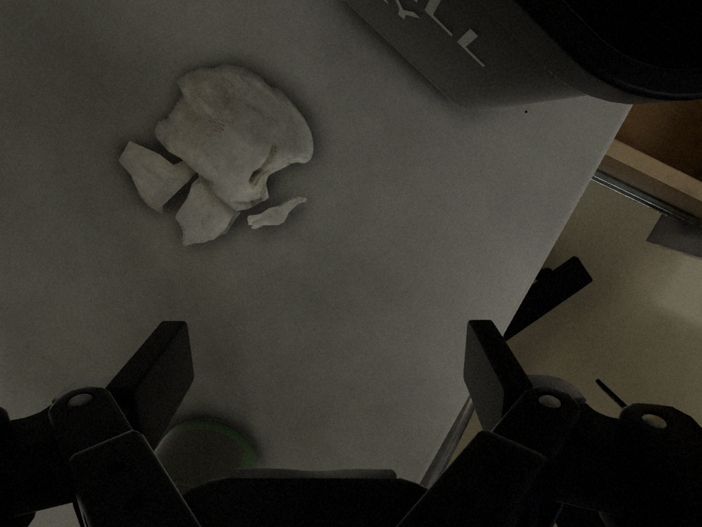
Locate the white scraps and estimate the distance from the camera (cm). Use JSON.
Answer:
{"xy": [219, 123], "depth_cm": 23.5}

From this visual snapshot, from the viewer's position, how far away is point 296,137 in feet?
0.764

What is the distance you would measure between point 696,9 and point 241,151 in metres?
0.183

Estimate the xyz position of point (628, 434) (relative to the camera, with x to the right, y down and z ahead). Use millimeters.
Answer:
(54, 33, 90)

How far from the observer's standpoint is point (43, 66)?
0.246m

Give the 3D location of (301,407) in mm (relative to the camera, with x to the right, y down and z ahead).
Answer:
(-31, 91, 294)

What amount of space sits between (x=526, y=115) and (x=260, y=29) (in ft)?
0.486

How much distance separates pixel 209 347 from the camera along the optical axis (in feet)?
0.932

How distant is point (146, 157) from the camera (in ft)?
0.817

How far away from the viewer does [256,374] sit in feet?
0.946

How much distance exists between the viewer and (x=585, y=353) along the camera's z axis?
4.009 ft

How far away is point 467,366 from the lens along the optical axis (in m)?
0.140

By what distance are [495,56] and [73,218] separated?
24.1cm

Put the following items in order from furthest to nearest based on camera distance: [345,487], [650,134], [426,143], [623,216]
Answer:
[623,216] > [650,134] > [426,143] > [345,487]

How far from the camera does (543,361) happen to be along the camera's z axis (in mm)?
1227

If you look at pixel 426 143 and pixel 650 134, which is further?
pixel 650 134

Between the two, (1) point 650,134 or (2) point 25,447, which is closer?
(2) point 25,447

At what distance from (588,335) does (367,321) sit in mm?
1121
